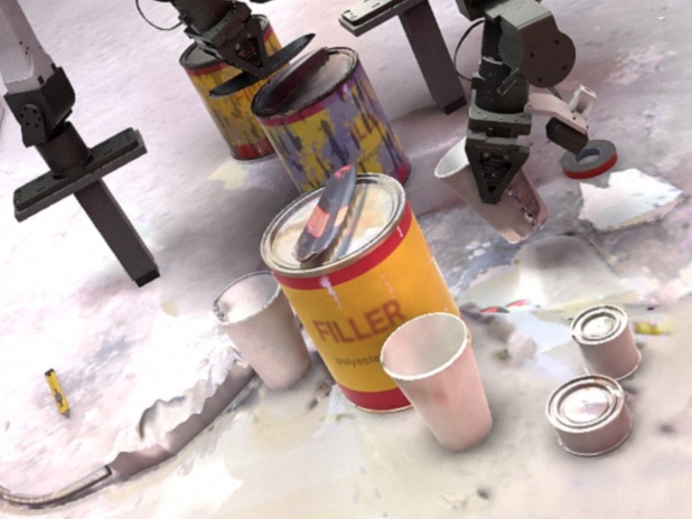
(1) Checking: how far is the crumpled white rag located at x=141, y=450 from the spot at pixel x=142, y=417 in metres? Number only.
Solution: 0.038
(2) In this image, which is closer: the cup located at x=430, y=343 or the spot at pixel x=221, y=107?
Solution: cup located at x=430, y=343
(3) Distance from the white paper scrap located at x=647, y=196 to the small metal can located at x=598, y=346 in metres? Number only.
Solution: 0.308
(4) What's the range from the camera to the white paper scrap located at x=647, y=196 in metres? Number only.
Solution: 1.144
